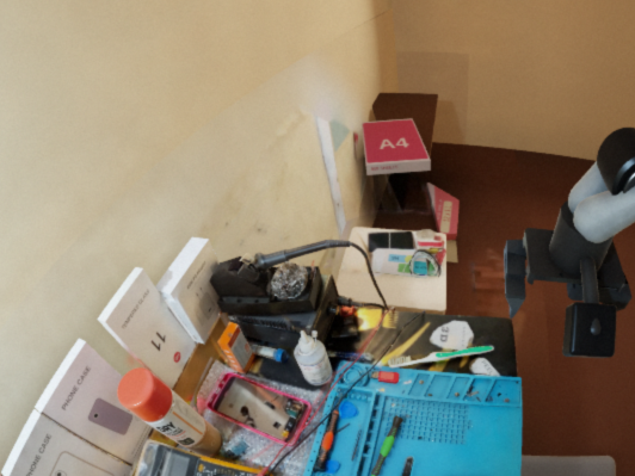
Q1. The phone case box at (113, 428) to the blue silicone mat at (475, 424), how far? Answer in a sentence.
A1. The phone case box at (113, 428) and the blue silicone mat at (475, 424) sit about 502 mm from each other.

Q2. Check which of the soldering iron stand at (252, 288) and the phone case box at (113, 428) is farther from the camera. Answer in a sentence.
A2. When the soldering iron stand at (252, 288) and the phone case box at (113, 428) are compared by camera distance, the farther is the soldering iron stand.

Q3. How far is the soldering iron stand at (252, 288) away from pixel (603, 443)? Answer in a sentence.
A3. The vector from the soldering iron stand at (252, 288) to pixel (603, 443) has a length of 1360 mm.

